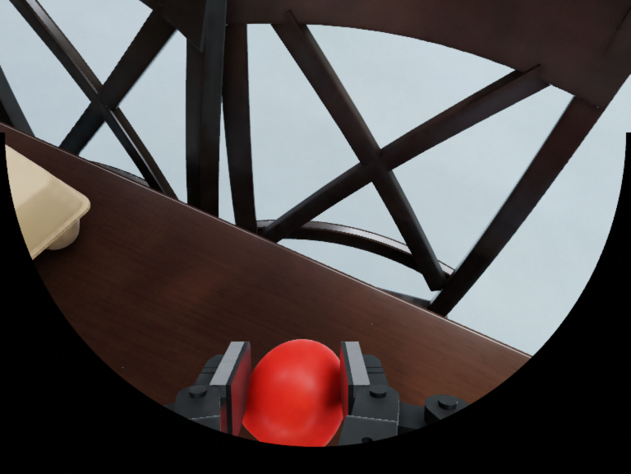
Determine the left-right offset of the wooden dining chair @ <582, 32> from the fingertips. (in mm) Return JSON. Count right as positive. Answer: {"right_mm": 243}
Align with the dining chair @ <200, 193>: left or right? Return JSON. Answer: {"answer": "left"}
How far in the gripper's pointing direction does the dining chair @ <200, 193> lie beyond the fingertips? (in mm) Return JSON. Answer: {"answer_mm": 395}
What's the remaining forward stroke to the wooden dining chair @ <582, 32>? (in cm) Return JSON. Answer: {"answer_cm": 26.0}
